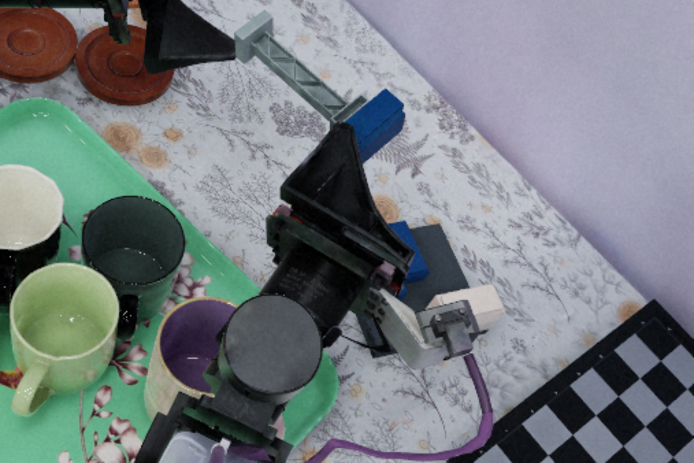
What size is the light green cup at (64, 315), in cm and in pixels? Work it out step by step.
Actual size ≈ 11.2 cm
Endpoints: (64, 263), (64, 394)
Size in pixels = 394 − 263 = 131 px
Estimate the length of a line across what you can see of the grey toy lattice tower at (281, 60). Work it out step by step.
Actual size ≈ 11.0 cm
Endpoints: (242, 26), (348, 118)
Size in pixels = √((348 − 242)² + (118 − 26)²) = 140 px
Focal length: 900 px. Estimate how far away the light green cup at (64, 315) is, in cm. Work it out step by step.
Distance = focal length × actual size / size in pixels = 900 × 11.2 / 131 = 76.9 cm
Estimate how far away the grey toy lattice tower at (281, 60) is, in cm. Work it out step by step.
Distance = focal length × actual size / size in pixels = 900 × 11.0 / 140 = 70.7 cm
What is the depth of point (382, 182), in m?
0.992
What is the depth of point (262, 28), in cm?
69.2
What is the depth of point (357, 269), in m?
0.582
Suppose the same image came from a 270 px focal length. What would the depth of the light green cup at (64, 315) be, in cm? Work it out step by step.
Distance = focal length × actual size / size in pixels = 270 × 11.2 / 131 = 23.1 cm
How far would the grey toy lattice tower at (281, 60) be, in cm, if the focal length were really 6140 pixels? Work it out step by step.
Distance = focal length × actual size / size in pixels = 6140 × 11.0 / 140 = 482.4 cm
